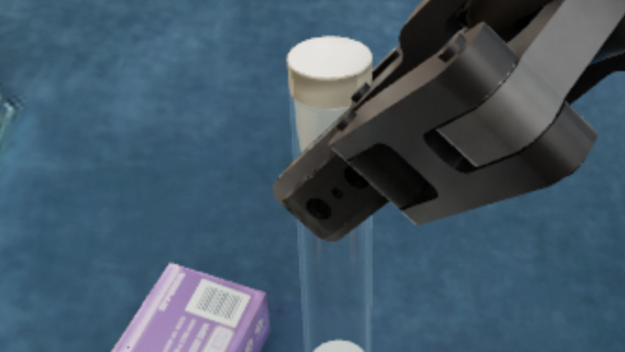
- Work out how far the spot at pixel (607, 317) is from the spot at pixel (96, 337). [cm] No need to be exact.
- The direct distance between the spot at pixel (607, 317) and the spot at pixel (96, 337) works out to 33 cm.
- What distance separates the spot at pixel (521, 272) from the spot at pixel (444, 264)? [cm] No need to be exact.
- Measured in 3D, the distance from the spot at pixel (521, 272) to the spot at pixel (444, 264) is 5 cm.
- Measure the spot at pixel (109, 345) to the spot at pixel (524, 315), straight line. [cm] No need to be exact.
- A string stretched from the spot at pixel (109, 345) to the spot at pixel (524, 315) would measure 26 cm.
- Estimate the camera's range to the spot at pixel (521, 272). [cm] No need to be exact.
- Along the camera's viewing axis, the spot at pixel (521, 272) is 59 cm out.
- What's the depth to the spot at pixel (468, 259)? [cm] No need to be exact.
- From the viewpoint of this photo, the spot at pixel (468, 259) is 60 cm away.
